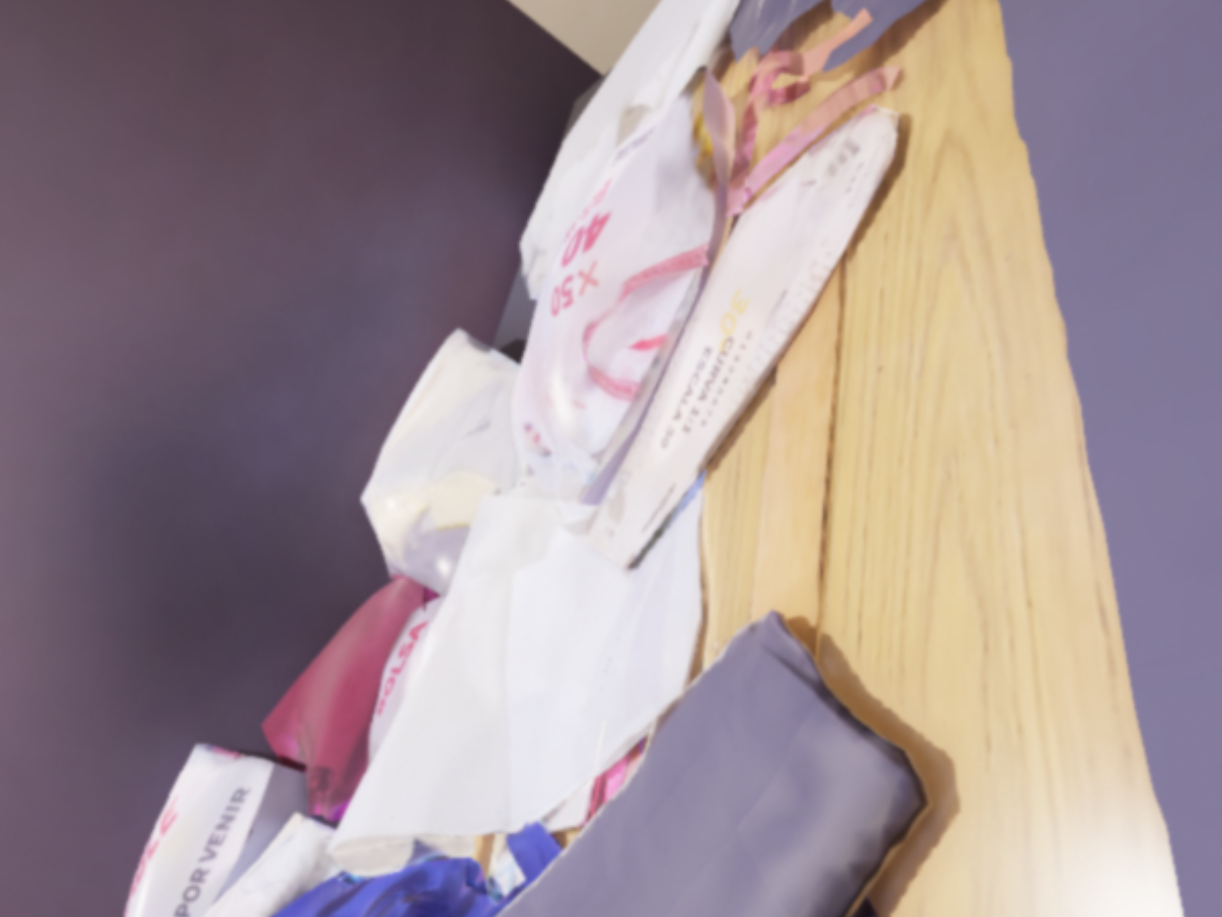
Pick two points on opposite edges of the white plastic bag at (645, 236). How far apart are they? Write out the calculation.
True span ≈ 42.2 cm
Edges: (531, 485), (717, 81)
Span in the image = √((717 − 531)² + (485 − 81)²) = 445 px
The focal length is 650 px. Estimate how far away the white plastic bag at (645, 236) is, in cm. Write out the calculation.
Distance = focal length × true span / span in the image = 650 × 42.2 / 445 = 61.6 cm
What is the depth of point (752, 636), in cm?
32.7
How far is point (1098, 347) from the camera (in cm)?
24.1
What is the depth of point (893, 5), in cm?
43.8
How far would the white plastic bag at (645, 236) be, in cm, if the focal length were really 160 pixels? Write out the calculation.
Distance = focal length × true span / span in the image = 160 × 42.2 / 445 = 15.2 cm
